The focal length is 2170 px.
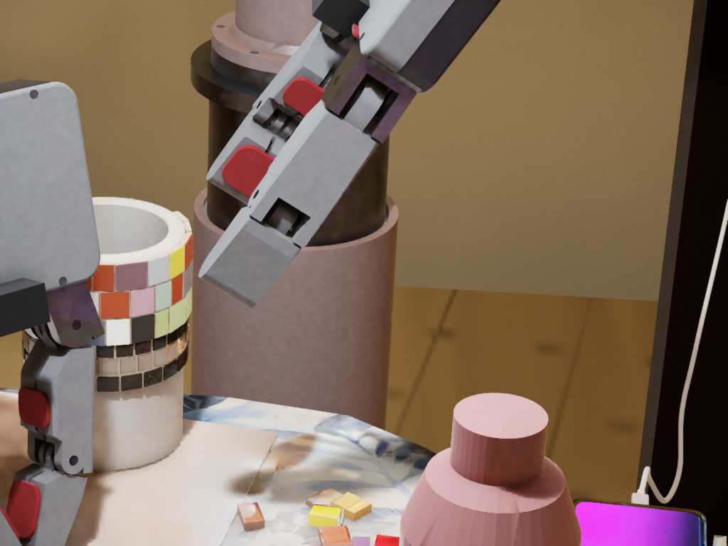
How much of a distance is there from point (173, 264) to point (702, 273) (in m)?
0.96

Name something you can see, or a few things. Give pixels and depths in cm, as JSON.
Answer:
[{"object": "terracotta tile", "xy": [252, 518], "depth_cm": 128.4}, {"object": "white charging cable", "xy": [680, 457], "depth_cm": 155.9}]

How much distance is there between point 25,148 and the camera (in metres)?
1.17

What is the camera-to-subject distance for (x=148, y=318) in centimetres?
129.3

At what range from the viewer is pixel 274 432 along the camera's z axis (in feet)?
4.55

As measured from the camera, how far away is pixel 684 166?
2.12m

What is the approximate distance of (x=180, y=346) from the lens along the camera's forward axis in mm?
1327

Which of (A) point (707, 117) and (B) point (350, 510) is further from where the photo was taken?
(A) point (707, 117)

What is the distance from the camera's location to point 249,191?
1.30 m

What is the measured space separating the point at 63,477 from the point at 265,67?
0.43 m

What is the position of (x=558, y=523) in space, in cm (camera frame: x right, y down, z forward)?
(8.2, 10.5, 91.2)

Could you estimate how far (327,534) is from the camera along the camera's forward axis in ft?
4.17

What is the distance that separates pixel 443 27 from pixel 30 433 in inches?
13.33

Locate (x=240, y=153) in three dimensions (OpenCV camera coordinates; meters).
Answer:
(-0.073, -0.071, 1.288)

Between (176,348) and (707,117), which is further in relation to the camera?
(707,117)

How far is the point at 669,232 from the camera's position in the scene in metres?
2.20

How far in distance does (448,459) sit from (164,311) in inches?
16.16
